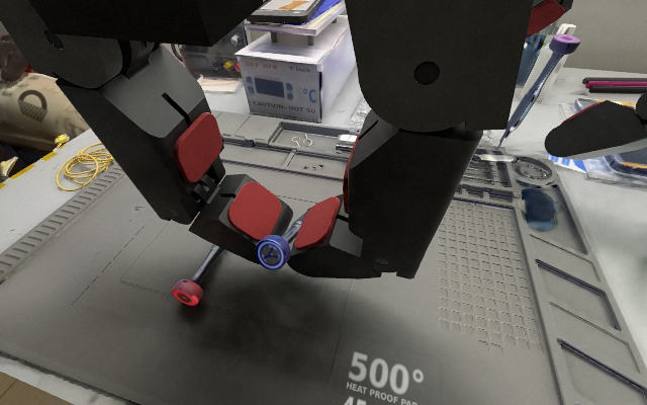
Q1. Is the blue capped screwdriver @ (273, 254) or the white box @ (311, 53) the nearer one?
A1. The blue capped screwdriver

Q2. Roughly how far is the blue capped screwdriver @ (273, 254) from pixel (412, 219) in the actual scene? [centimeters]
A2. About 8.3 centimetres

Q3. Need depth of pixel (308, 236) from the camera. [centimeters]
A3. About 16.7 centimetres

